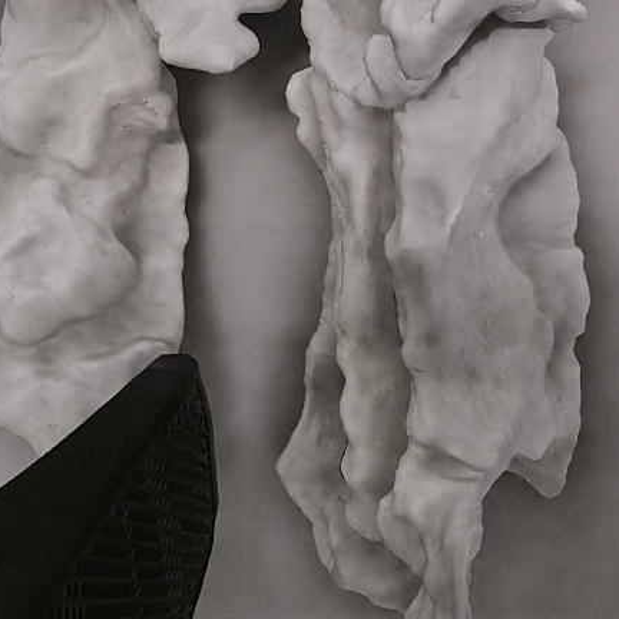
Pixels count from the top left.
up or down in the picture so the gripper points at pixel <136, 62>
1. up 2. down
1.
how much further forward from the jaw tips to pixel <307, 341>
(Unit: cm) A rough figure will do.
3 cm.
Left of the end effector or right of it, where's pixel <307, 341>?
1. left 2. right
1.
